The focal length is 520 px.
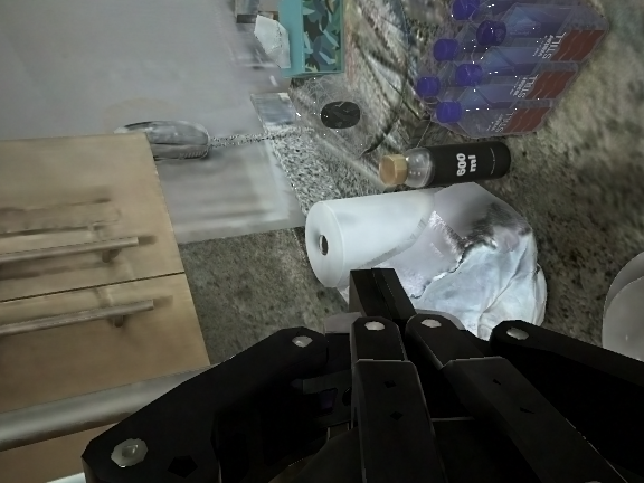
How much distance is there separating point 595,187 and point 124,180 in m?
0.672

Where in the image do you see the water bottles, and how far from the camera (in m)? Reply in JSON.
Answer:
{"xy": [503, 40], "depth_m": 0.672}

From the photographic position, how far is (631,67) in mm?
714

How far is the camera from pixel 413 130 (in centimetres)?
95.5

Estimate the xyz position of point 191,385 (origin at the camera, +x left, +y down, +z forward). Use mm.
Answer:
(25, 28, 98)

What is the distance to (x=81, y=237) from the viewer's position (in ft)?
2.010

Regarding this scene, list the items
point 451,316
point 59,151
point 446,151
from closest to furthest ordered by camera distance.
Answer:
point 451,316
point 59,151
point 446,151

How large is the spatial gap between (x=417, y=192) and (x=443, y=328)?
924 millimetres

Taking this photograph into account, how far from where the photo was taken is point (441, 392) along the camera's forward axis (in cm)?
10.8

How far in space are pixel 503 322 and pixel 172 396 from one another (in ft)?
0.262

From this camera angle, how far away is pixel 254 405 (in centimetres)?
10.2

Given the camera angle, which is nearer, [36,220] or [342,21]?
[36,220]

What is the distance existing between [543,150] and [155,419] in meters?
0.872

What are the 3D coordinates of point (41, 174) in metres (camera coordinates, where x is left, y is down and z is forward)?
(0.368, -0.088, 0.656)

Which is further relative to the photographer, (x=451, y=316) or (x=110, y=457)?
(x=451, y=316)

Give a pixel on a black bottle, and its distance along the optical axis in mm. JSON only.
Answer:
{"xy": [406, 168], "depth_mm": 830}

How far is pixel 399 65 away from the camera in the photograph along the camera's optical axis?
95.7 centimetres

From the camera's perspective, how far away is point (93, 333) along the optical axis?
54.2 centimetres

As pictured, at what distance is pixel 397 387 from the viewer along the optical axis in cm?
9.5
